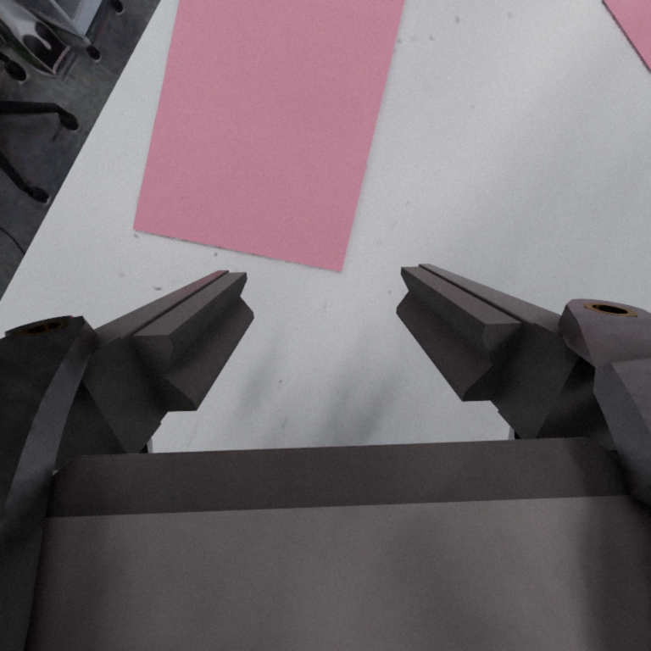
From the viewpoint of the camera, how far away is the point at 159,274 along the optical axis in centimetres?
23.1

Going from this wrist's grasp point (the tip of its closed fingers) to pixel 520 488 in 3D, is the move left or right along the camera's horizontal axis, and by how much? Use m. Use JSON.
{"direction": "right", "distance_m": 0.016}

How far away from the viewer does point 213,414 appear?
230mm

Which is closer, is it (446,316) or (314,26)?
(446,316)

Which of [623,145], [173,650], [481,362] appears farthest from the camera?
[623,145]

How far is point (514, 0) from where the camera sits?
0.688ft

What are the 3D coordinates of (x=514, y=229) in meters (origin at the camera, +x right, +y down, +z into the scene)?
(0.173, -0.088, 0.213)

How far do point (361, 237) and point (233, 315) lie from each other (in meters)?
0.168

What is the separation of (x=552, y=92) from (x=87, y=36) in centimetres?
187.0

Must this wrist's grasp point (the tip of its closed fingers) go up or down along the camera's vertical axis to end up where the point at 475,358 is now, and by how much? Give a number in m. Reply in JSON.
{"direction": "down", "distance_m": 0.025}

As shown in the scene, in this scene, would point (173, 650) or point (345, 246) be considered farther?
point (345, 246)

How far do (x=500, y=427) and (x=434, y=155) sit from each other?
0.853 feet

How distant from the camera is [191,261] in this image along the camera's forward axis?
0.229 metres

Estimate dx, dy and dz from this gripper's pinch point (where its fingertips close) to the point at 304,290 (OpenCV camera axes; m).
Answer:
(-0.019, -0.017, 0.115)

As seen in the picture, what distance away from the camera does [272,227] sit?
22.2cm

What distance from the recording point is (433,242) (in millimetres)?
217

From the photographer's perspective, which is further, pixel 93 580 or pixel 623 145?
pixel 623 145

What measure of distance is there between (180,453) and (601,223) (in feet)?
1.110

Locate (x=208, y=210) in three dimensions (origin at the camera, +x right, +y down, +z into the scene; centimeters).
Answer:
(-11.3, -11.1, 22.4)

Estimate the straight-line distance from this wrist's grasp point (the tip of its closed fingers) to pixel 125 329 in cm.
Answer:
7.5

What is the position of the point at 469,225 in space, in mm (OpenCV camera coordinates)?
(133, -93, 215)

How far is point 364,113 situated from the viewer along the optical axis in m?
0.216

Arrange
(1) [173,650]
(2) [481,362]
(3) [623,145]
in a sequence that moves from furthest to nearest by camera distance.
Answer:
1. (3) [623,145]
2. (2) [481,362]
3. (1) [173,650]

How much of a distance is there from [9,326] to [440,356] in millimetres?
397

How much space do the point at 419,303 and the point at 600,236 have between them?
253mm

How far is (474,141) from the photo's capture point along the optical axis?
21.4cm

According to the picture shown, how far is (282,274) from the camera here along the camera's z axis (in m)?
0.224
